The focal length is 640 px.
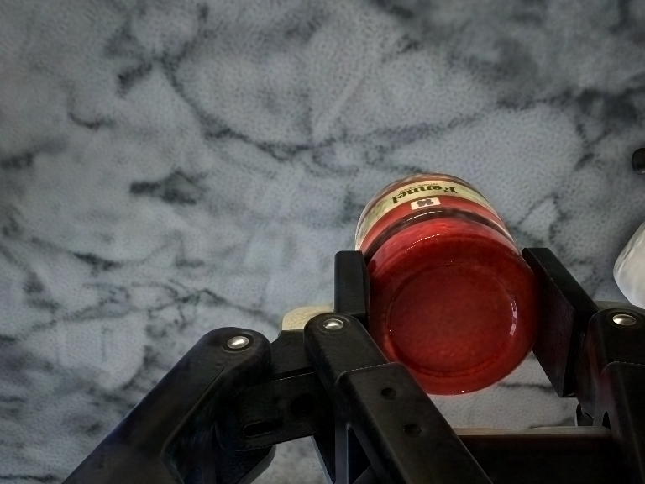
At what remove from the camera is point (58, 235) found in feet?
0.902

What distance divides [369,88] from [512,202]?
0.080m

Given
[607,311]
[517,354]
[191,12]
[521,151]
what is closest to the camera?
[607,311]

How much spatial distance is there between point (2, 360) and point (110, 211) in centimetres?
9.3

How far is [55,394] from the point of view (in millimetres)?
304

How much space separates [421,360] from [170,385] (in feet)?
0.236

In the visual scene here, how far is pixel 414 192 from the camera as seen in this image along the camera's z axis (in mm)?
176

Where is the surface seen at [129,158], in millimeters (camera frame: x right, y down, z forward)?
(-79, -34, 264)

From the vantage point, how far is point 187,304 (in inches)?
11.38

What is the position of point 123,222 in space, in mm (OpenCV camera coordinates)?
(-85, -8, 274)

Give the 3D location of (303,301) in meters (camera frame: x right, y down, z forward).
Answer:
(-0.009, 0.027, 0.290)

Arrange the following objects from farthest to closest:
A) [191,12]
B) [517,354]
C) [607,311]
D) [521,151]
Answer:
[521,151]
[191,12]
[517,354]
[607,311]

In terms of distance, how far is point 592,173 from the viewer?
0.892 ft

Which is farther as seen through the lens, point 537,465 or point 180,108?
point 180,108

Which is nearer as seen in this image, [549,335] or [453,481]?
[453,481]

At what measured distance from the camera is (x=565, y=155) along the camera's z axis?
0.269m

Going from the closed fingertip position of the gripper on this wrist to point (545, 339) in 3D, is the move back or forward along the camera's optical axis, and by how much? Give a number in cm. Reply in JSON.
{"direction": "back", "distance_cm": 2.4}

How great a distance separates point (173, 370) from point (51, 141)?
182 mm

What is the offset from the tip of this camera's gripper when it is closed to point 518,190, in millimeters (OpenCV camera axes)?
(53, -32, 101)

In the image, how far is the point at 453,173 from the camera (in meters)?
0.270

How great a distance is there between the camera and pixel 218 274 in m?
0.284

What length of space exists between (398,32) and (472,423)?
191 mm

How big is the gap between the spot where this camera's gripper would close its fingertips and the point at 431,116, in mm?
109

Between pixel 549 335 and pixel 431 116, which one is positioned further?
pixel 431 116

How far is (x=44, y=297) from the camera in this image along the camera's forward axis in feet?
0.937

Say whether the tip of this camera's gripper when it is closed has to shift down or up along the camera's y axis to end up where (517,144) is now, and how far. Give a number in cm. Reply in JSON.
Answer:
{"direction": "up", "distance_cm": 5.0}

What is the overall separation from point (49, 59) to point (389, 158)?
14.0cm
